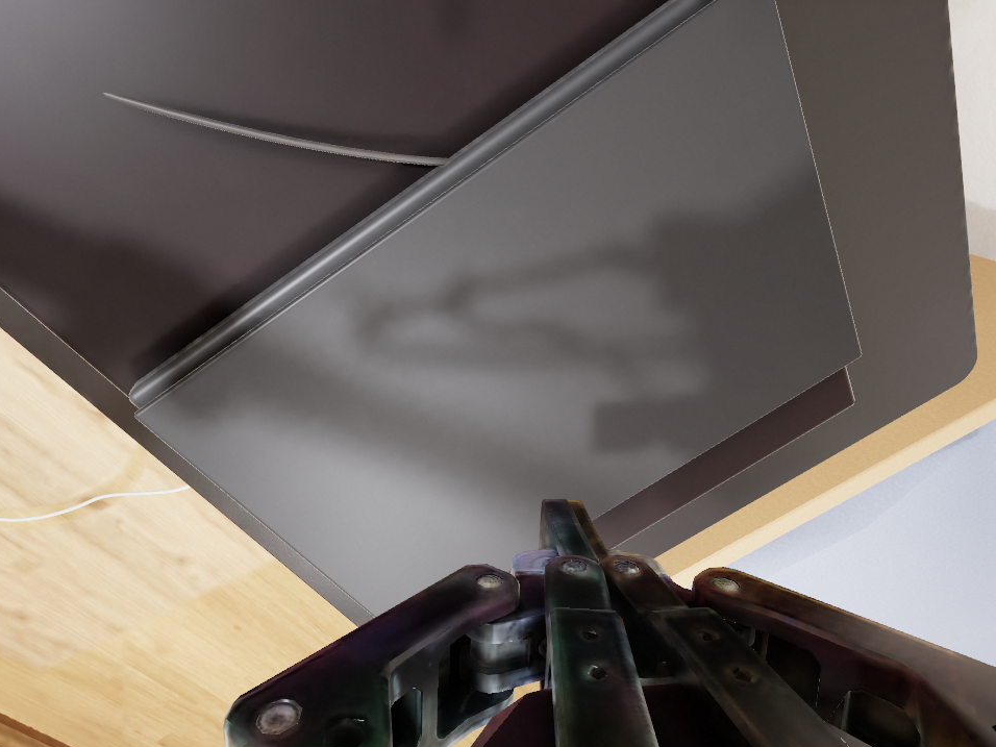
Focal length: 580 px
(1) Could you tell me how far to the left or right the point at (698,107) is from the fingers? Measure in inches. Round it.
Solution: right: 3
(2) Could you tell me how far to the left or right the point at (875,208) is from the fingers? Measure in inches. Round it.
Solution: right: 11
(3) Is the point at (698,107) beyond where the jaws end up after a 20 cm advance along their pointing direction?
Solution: no
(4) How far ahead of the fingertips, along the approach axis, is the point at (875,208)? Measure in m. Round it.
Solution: 0.29
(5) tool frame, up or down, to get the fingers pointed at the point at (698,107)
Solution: up
